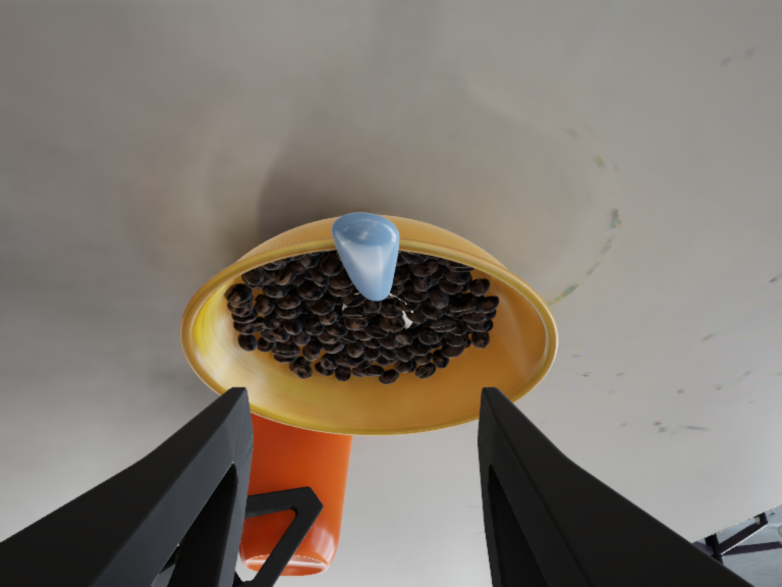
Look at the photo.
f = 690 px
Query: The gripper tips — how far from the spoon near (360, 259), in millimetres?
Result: Distance is 80 millimetres.
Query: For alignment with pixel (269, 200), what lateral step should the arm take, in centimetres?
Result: About 4.4 centimetres to the left, I think.
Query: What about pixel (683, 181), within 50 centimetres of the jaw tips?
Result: Yes
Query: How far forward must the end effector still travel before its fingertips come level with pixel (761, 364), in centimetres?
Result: 20.6 centimetres or so.
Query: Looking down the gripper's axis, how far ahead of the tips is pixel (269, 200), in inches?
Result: 6.2 inches from the fingertips.
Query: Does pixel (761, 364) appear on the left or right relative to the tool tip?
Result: I'm going with right.
